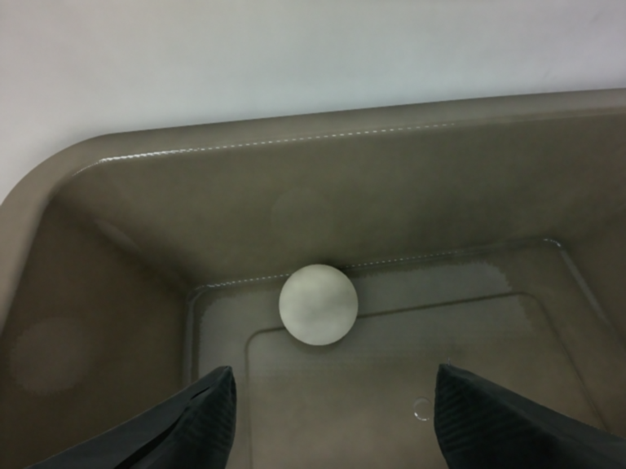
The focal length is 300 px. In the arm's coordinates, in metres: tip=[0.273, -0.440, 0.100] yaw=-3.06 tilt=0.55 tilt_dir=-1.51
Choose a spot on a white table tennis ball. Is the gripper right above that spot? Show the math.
White table tennis ball: at (311, 295)
Where the gripper would land: (325, 394)
Error right in the picture ≈ -0.008 m
Error up in the picture ≈ 0.039 m
Picture right, in the arm's axes = (cos(yaw), sin(yaw)) = (cos(-3.06), sin(-3.06)) = (-0.997, -0.082)
Picture up, in the arm's axes = (-sin(yaw), cos(yaw)) = (0.082, -0.997)
Move = error right · picture right + error up · picture up = -0.008 · (-0.997, -0.082) + 0.039 · (0.082, -0.997) = (0.011, -0.038) m
Goal = tip + move = (0.273, -0.440) + (0.011, -0.038) = (0.284, -0.478) m
Distance to move = √(0.011² + (-0.038)²) = 0.040 m
Lined up (within 0.02 m)? 0.040 ≥ 0.02, so no
